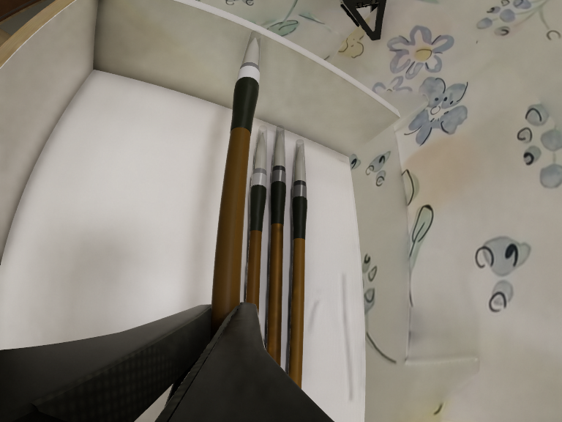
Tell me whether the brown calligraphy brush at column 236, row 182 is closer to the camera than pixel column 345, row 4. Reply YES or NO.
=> YES
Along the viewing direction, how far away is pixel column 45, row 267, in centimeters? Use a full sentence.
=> The camera sees pixel column 45, row 267 at a depth of 8.9 centimeters.
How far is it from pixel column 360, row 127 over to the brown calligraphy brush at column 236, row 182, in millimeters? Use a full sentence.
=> The real-world distance between pixel column 360, row 127 and the brown calligraphy brush at column 236, row 182 is approximately 161 millimeters.
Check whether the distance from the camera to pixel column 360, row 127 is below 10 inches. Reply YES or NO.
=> YES
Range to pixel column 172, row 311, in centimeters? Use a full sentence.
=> Measured from the camera, pixel column 172, row 311 is 11.6 centimeters away.
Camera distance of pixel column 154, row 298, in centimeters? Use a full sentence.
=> The estimated depth of pixel column 154, row 298 from the camera is 11.4 centimeters.
